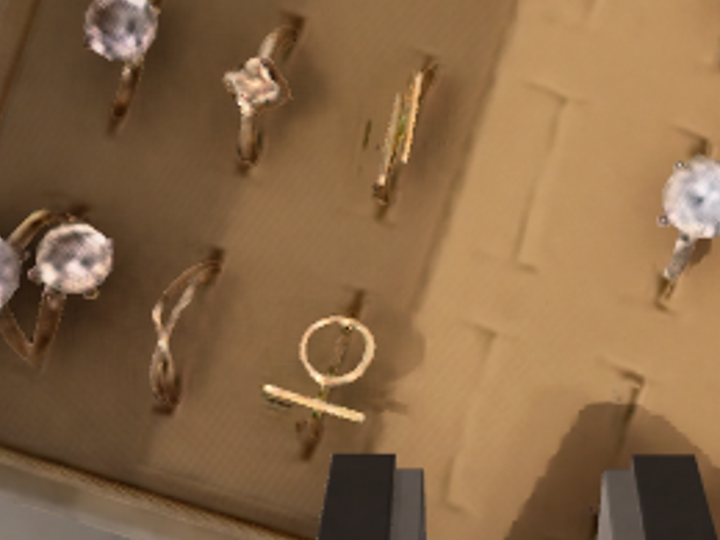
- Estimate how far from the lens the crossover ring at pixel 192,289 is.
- Somewhere near 17.2 centimetres.
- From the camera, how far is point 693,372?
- Maybe 17.1 centimetres.
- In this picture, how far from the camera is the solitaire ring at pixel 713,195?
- It's 16.3 centimetres away.
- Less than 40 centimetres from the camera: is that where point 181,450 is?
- yes
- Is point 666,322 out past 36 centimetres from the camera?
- no
